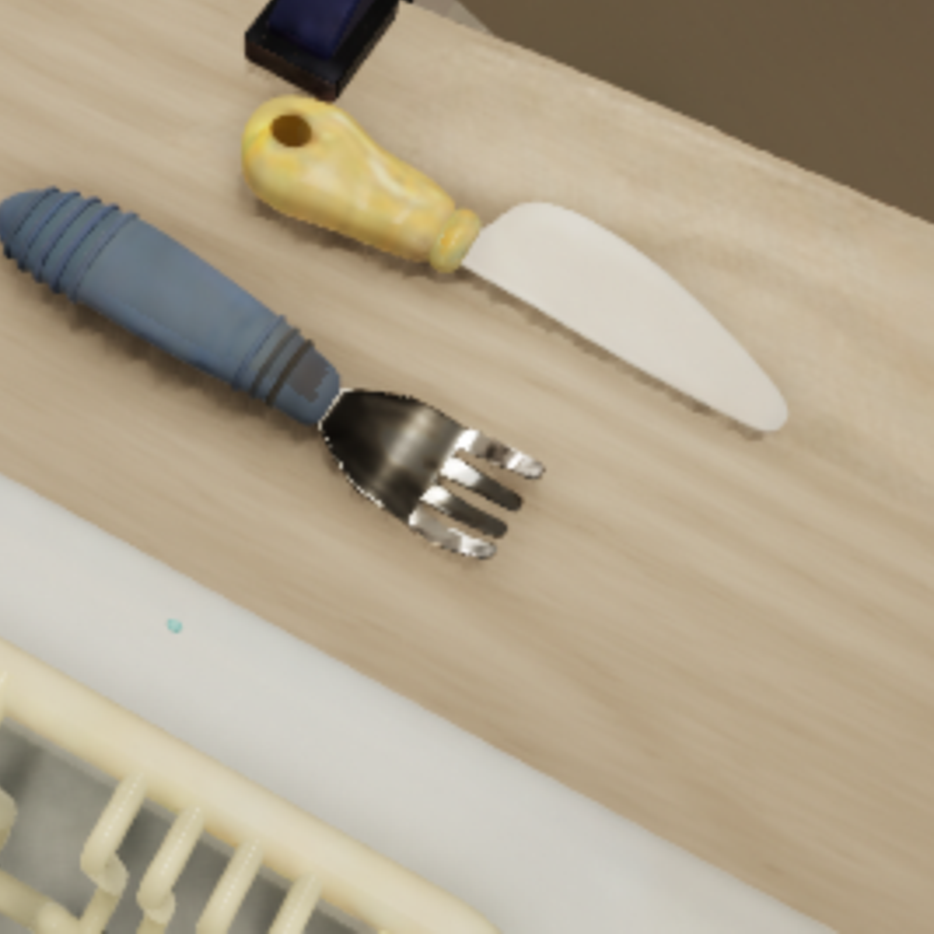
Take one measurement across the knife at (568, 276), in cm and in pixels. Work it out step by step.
Actual span ≈ 12.5 cm
Edges: (245, 128), (759, 364)
Span in the image = √((759 − 245)² + (364 − 128)²) = 566 px
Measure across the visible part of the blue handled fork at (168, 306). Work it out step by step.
Actual span ≈ 11.5 cm
Edges: (0, 203), (452, 482)
Span in the image = √((452 − 0)² + (482 − 203)²) = 531 px
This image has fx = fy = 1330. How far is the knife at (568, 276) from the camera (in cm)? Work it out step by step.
Distance from the camera = focal length × actual span ÷ span in the image = 1330 × 12.5 ÷ 566 = 29.4 cm
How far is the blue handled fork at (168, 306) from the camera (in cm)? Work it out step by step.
Distance from the camera = focal length × actual span ÷ span in the image = 1330 × 11.5 ÷ 531 = 28.8 cm
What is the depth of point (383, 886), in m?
0.165
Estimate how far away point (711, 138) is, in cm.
31.9
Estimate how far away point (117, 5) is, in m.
0.326
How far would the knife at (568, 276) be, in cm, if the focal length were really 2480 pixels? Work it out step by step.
Distance from the camera = focal length × actual span ÷ span in the image = 2480 × 12.5 ÷ 566 = 54.8 cm
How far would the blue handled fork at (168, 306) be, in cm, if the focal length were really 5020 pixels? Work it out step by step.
Distance from the camera = focal length × actual span ÷ span in the image = 5020 × 11.5 ÷ 531 = 108.7 cm
